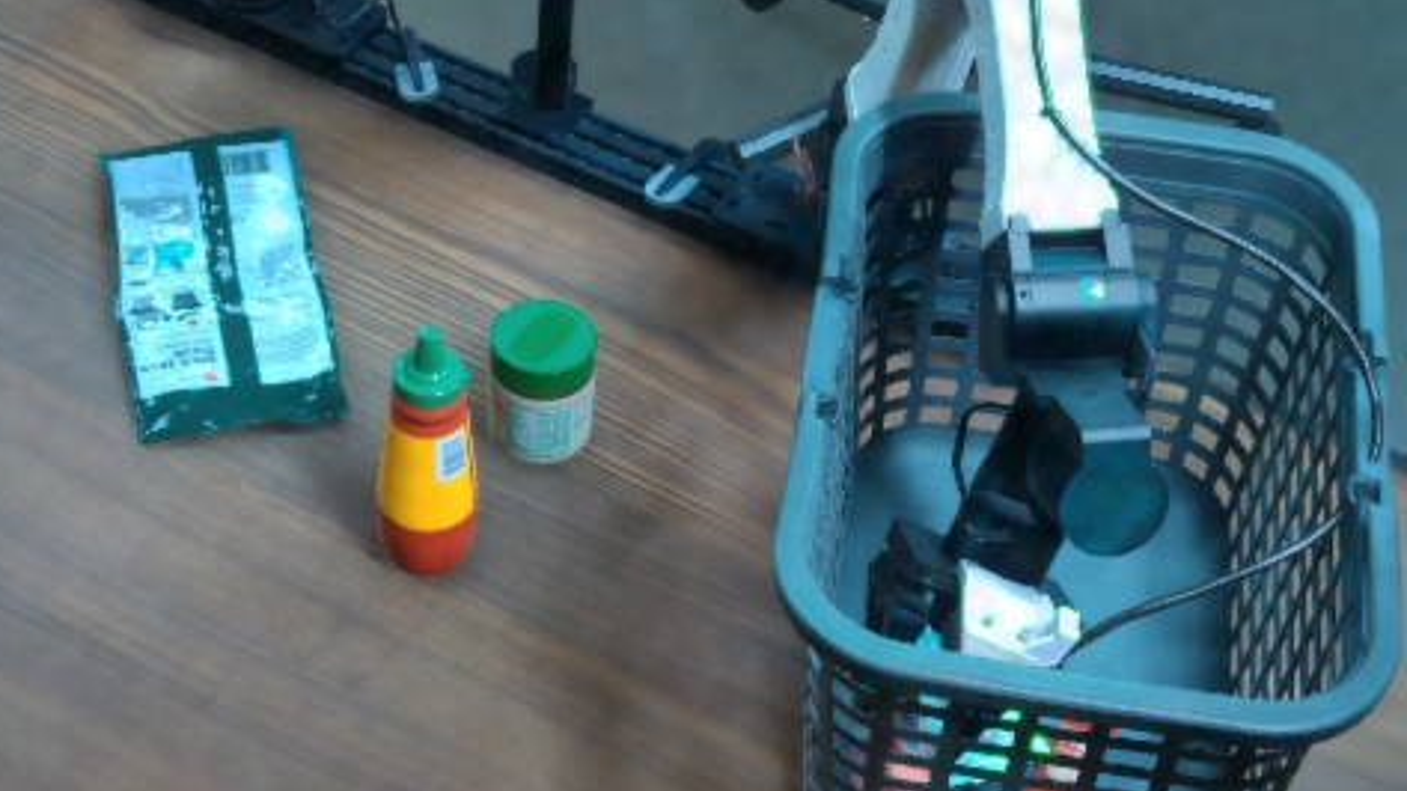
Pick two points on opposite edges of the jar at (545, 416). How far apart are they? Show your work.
Physical span ≈ 6.5 cm
Edge pixels: (488, 411), (591, 420)
Span in the image = √((591 − 488)² + (420 − 411)²) = 103 px
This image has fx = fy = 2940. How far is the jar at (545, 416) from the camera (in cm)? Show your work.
Distance from the camera = focal length × physical span / span in the image = 2940 × 6.5 / 103 = 185.5 cm
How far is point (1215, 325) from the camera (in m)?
1.743
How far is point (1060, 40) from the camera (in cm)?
155.2
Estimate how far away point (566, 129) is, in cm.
206.5
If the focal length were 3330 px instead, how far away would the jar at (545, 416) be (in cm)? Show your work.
Distance from the camera = focal length × physical span / span in the image = 3330 × 6.5 / 103 = 210.1 cm
